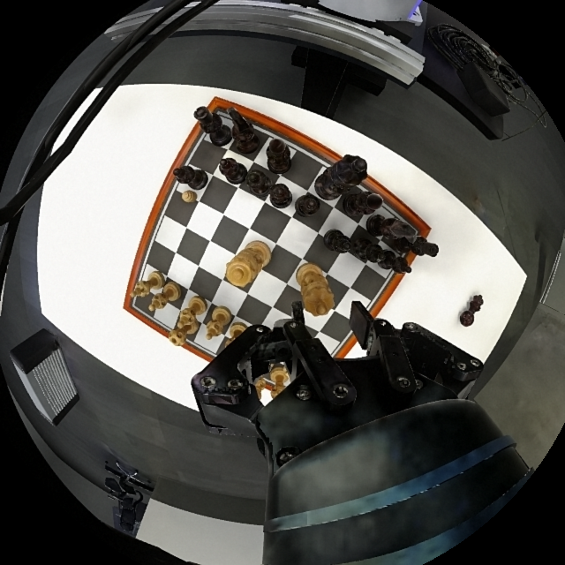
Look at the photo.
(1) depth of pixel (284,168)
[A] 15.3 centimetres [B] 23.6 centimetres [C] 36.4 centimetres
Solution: [B] 23.6 centimetres
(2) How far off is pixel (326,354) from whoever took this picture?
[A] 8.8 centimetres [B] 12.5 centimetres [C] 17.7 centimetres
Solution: [A] 8.8 centimetres
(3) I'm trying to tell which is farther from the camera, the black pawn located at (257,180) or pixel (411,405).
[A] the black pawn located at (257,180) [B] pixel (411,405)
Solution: [A] the black pawn located at (257,180)
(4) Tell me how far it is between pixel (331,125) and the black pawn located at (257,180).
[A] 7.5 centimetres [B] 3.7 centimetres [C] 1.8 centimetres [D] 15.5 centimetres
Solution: [D] 15.5 centimetres
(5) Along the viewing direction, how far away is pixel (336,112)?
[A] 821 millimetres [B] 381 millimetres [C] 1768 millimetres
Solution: [A] 821 millimetres
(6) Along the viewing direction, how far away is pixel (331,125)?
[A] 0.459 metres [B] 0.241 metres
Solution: [B] 0.241 metres
